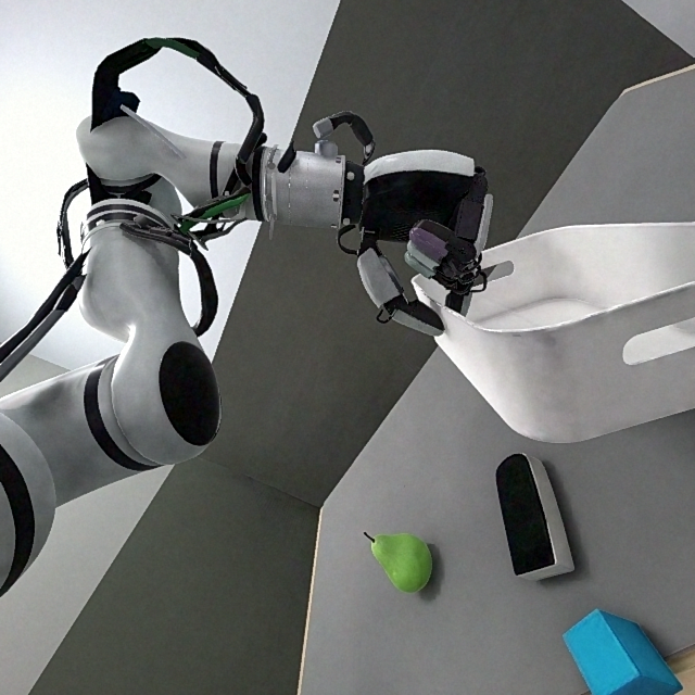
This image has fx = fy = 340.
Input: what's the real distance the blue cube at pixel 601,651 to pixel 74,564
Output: 1784 mm
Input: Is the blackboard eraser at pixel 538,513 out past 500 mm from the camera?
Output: no
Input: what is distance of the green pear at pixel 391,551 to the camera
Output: 473 mm
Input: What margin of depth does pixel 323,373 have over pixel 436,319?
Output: 739 mm
